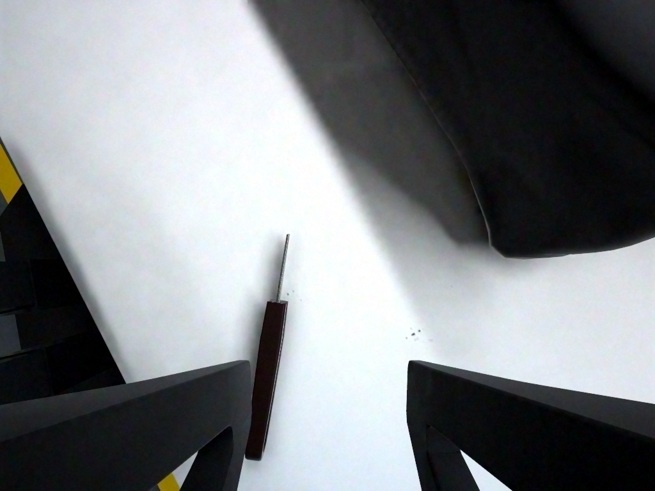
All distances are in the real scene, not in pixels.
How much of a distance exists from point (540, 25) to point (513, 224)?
77 mm

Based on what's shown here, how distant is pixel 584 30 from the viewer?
85 mm

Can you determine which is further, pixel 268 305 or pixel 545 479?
pixel 268 305

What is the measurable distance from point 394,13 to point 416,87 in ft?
0.12

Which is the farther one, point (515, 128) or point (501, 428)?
point (515, 128)

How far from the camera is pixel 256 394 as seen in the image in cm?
15.4

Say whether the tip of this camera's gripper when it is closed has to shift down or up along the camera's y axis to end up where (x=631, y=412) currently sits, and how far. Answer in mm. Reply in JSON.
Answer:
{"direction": "up", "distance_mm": 18}

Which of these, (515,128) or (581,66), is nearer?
(581,66)

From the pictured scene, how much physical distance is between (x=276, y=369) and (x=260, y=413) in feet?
0.07

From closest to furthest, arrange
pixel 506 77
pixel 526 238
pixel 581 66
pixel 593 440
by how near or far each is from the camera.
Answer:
pixel 593 440 → pixel 581 66 → pixel 506 77 → pixel 526 238

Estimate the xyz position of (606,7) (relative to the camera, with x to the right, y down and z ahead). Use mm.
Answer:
(67, -57, 82)

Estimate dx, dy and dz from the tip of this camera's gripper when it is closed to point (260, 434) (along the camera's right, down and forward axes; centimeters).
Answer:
(-3.0, 5.2, 7.7)

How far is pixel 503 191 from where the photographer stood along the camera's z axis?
14.5cm

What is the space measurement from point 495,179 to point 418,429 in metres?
0.12

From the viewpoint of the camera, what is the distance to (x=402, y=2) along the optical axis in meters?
0.14

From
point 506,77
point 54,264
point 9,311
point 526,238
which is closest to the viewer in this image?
point 506,77

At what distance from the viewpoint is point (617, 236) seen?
110 millimetres

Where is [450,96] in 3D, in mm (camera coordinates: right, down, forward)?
(53, -64, 147)

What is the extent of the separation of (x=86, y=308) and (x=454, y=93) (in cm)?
80.8

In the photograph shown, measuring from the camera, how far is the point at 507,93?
4.52 inches

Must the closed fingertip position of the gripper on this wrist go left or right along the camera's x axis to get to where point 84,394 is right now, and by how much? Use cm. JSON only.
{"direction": "left", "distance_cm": 2.5}

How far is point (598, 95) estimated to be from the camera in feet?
0.29

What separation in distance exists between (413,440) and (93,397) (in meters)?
0.06

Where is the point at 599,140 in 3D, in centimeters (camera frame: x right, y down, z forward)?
(7.6, -2.9, 9.6)

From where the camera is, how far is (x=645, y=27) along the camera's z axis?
7.9 centimetres

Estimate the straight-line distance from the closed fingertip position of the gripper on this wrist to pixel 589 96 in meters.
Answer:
0.10

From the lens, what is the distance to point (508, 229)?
15.0 cm
